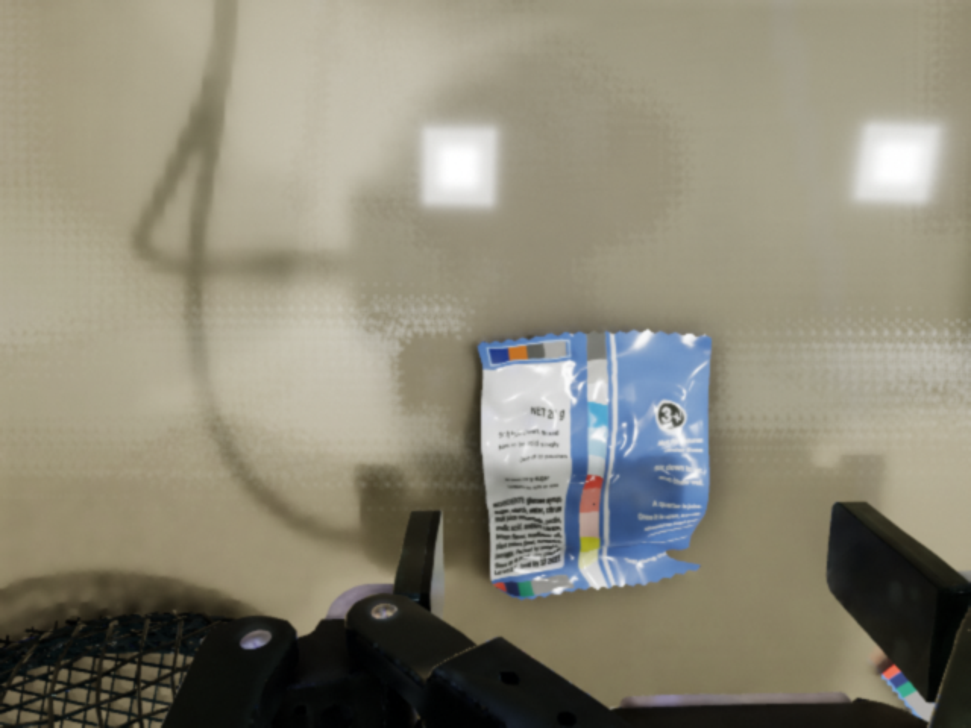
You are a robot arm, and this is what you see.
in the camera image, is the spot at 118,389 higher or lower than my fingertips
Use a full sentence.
The spot at 118,389 is higher in the camera image.
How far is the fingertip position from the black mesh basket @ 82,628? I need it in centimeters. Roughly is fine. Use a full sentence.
Measured at the fingertips, my distance to the black mesh basket @ 82,628 is 16 cm.
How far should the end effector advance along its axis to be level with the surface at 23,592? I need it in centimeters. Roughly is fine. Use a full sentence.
Projected onto the approach axis, the distance from the fingertips to the surface at 23,592 comes to 4 cm.
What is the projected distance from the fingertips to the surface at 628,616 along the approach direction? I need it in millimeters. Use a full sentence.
The forward offset of the surface at 628,616 from the gripper's fingertips along the gripper's axis is 43 mm.
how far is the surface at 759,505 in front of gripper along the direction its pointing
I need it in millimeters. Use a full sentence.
Looking down the gripper's axis, the fingertips are behind the surface at 759,505 by 43 mm.
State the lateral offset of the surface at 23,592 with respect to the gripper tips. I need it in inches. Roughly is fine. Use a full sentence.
The lateral move that lines the hand up with the surface at 23,592 is 7 in left.
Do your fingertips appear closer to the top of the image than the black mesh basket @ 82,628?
Yes.
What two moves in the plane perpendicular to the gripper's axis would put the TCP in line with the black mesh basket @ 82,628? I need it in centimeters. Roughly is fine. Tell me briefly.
It's 15 cm left and 5 cm down.
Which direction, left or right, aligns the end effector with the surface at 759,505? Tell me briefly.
The surface at 759,505 lies to the gripper's right.
